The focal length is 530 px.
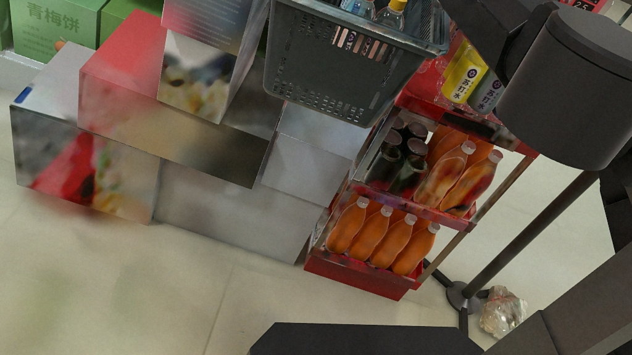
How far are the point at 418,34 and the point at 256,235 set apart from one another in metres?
0.774

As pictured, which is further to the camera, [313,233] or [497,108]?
[313,233]

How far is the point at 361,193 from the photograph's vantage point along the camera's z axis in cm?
130.9

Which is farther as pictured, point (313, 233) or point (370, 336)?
point (313, 233)

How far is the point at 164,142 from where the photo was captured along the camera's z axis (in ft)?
4.252

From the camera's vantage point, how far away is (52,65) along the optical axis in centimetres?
142.2

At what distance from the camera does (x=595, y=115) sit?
1.479 feet

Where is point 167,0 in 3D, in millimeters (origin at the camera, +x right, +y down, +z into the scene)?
(-279, -333, 997)

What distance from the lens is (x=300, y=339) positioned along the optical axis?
46.97 inches

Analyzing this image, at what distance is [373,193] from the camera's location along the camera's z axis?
4.274 feet

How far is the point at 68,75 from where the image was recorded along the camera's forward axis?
1.418m

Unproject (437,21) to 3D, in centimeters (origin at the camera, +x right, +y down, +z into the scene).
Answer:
(21.5, -27.6, 93.8)

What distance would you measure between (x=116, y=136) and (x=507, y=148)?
92.3 cm

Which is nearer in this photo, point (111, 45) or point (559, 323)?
point (559, 323)

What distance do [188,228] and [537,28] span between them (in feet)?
4.077

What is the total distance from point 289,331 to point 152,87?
2.114ft

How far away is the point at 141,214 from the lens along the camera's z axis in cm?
150.5

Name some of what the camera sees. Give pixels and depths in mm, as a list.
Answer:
- shopping basket (335,72): 948 mm
- orange drink bottle (437,182): 1275 mm
- red display stand (372,283): 1607 mm
- light grey rectangular panel (328,169): 1313 mm
